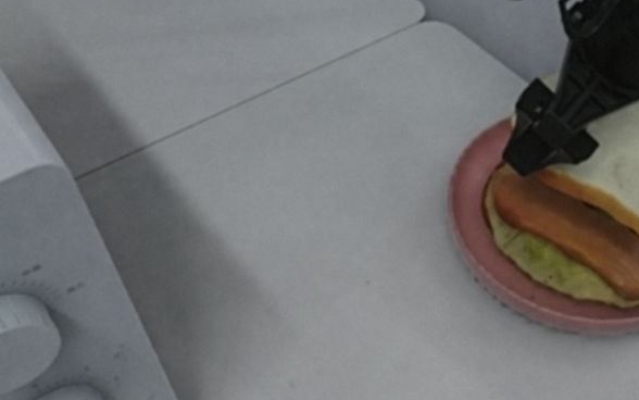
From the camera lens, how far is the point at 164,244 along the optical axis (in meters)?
0.59

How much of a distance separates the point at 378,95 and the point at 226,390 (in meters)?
0.30

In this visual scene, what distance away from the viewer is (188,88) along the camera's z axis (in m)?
0.70

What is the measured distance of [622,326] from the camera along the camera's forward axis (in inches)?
18.64

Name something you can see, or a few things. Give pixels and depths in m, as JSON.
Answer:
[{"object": "lettuce", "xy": [544, 263], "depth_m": 0.516}]

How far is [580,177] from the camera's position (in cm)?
45.2

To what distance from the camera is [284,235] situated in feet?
1.92

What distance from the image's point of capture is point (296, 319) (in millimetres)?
538

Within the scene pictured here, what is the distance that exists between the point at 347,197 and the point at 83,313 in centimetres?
28.2

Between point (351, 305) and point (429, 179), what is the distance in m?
0.13

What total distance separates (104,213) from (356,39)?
0.28 meters

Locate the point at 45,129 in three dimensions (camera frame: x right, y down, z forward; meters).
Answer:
(-0.223, -0.061, 0.680)

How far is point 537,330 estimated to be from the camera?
0.51 metres

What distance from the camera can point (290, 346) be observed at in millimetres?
524

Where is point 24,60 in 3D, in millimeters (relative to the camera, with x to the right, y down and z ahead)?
(-262, -130, 742)
